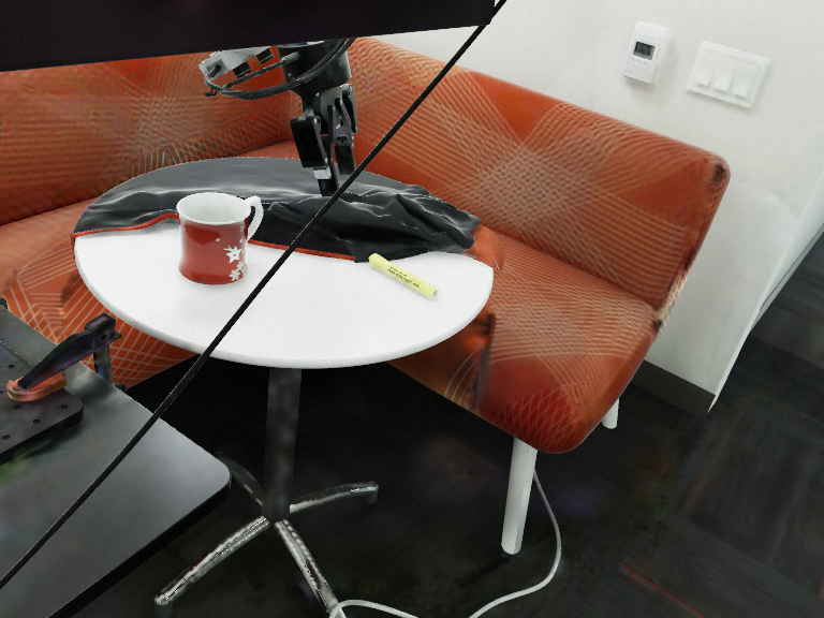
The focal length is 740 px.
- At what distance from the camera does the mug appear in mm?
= 935
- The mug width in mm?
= 89
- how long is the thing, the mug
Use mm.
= 127
